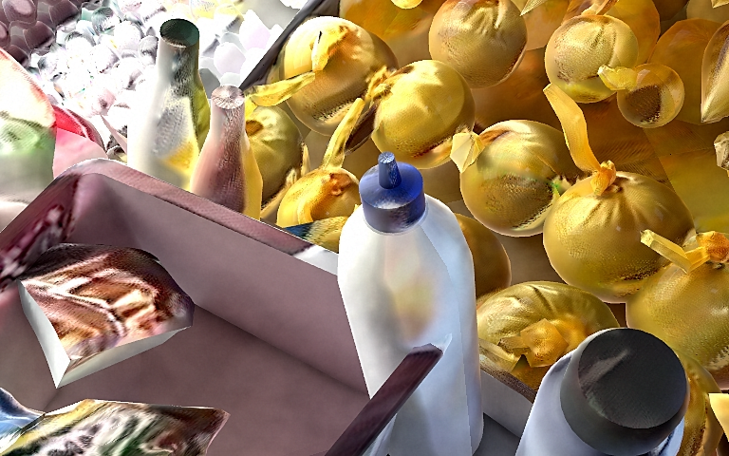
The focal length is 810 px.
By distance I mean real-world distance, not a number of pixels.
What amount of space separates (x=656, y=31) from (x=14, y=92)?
0.676 metres

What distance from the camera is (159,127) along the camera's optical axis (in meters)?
0.573

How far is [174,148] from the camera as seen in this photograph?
1.920 feet

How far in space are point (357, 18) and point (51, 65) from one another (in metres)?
0.430

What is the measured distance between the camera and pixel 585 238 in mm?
748

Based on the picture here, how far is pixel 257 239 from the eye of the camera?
517 mm

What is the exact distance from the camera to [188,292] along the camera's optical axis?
0.664 metres

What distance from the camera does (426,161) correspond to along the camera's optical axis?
0.848 metres

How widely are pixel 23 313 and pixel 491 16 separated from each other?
1.806ft

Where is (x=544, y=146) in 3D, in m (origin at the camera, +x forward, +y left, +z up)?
(0.799, -0.177, 0.080)

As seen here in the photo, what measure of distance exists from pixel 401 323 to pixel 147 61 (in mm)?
783

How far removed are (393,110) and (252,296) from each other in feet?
1.014

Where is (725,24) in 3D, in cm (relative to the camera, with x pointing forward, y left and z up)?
(76.6, -34.1, 19.2)

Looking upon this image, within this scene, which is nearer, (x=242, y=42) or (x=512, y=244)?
(x=512, y=244)

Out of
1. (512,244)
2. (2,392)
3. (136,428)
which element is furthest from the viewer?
(512,244)

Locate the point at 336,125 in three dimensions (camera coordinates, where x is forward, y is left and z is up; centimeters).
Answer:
(88.2, 3.0, 11.1)

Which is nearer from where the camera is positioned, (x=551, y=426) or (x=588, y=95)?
(x=551, y=426)

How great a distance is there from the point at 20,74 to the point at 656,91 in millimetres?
591

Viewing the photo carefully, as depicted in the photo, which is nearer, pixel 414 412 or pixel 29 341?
pixel 414 412

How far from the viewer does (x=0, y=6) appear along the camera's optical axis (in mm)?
1149

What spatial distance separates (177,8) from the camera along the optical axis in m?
1.131

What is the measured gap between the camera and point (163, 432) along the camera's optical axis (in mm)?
472

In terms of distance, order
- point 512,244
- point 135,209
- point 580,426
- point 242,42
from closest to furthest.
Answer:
point 580,426
point 135,209
point 512,244
point 242,42
